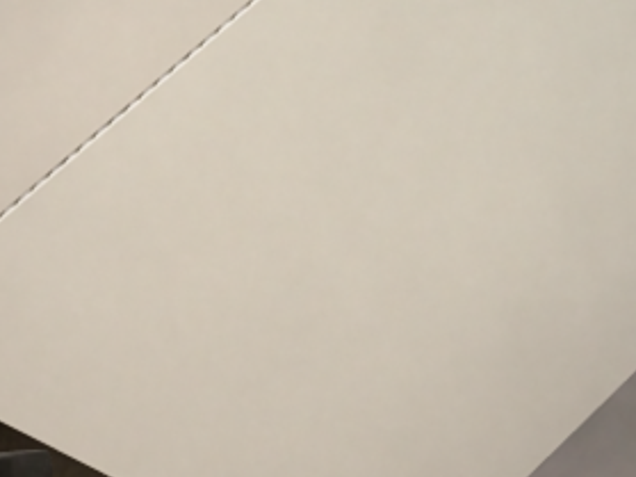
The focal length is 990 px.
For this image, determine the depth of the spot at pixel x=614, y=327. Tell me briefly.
Depth: 0.810 m.
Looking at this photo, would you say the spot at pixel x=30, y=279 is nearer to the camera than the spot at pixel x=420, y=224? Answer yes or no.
Yes
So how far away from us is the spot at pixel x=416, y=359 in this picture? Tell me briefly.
Depth: 0.589 m.
